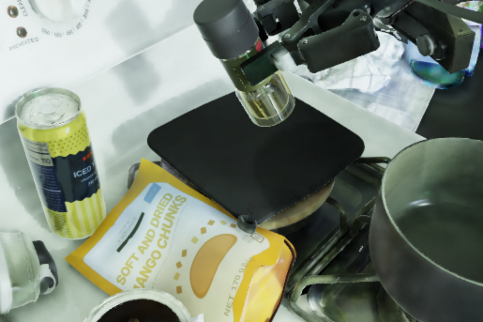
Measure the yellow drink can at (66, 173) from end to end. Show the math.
Real span ~ 15.1 cm
Opposite edges: (42, 88), (85, 238)
Apparent span = sqrt((85 - 42)**2 + (238 - 88)**2) = 156 px
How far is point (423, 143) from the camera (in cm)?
50.6
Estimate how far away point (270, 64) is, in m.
0.461
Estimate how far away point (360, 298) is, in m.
0.557
